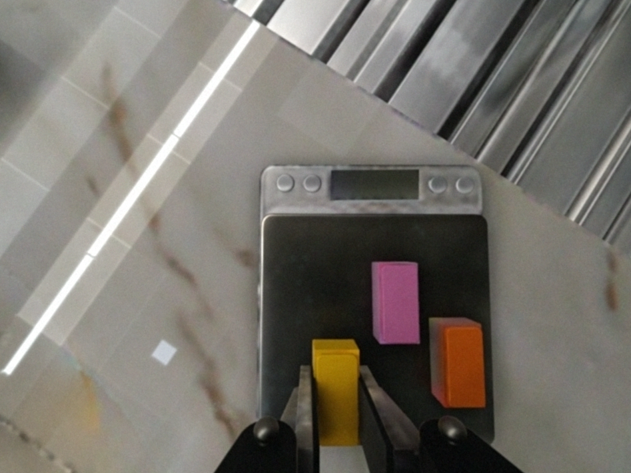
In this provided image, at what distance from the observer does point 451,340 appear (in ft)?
0.302

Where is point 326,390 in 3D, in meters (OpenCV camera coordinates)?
(0.004, 0.051, 0.078)

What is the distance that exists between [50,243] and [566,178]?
0.274 m

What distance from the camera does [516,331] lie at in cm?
12.4

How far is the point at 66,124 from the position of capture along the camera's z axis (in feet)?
0.406

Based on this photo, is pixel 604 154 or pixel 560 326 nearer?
pixel 560 326

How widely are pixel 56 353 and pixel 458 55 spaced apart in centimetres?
26.4

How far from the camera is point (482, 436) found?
10.1 centimetres

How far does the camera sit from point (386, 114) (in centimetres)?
13.0

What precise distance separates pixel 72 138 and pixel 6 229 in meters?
0.059

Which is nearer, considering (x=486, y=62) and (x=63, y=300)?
(x=63, y=300)

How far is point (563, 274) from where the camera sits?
127mm

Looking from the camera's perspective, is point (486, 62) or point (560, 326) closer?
point (560, 326)

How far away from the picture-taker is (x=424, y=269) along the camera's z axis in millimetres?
106

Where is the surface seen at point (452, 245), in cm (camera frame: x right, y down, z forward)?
(6.0, 0.4, 10.7)

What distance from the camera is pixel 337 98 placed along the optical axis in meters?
0.130

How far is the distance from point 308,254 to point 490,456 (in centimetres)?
7.8

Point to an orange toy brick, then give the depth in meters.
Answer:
(455, 373), 0.091 meters

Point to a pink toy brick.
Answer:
(393, 310)
